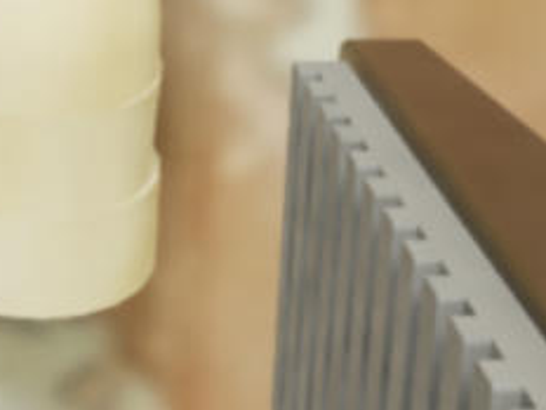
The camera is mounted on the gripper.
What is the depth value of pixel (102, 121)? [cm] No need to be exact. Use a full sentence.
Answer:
Pixel (102, 121) has a depth from the camera of 18 cm.
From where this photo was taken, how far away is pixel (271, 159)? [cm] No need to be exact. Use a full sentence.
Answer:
The distance between the lens and pixel (271, 159) is 21 cm.
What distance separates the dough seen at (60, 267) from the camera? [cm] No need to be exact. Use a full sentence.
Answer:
The image puts the dough seen at (60, 267) at a depth of 18 cm.
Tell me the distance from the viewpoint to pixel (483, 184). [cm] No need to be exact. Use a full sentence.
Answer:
Measured from the camera, pixel (483, 184) is 8 cm away.
